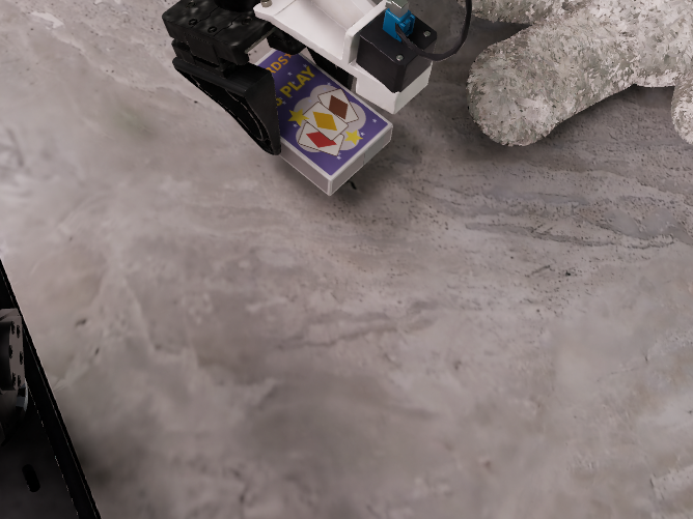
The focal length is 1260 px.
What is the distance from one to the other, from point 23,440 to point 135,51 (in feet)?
0.924

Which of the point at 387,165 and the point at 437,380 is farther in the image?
the point at 387,165

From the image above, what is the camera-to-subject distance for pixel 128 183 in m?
0.778

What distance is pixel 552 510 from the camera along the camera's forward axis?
69.7 centimetres

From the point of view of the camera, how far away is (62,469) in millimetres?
691

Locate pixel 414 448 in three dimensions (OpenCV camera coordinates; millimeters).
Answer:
(38, 107, 709)

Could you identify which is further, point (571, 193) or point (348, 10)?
point (571, 193)

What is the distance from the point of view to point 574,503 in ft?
2.295

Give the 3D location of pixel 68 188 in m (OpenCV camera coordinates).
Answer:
(-0.170, -0.044, 0.774)

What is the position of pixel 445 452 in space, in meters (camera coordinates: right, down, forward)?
(0.056, 0.109, 0.709)

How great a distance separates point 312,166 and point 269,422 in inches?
5.84

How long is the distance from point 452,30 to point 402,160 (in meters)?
0.113

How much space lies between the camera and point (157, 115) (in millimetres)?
803

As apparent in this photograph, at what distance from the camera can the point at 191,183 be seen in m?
0.781

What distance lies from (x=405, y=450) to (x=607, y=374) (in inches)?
5.15

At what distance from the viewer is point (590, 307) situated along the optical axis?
759mm

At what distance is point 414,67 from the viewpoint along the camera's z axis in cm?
63.0

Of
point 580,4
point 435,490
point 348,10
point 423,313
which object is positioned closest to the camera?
point 348,10

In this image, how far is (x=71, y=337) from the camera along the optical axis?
728 mm

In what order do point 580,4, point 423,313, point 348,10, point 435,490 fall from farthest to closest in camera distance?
point 580,4 → point 423,313 → point 435,490 → point 348,10

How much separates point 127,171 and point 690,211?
14.04 inches

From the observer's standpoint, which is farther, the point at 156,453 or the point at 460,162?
the point at 460,162

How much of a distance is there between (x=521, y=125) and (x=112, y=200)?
0.254 m
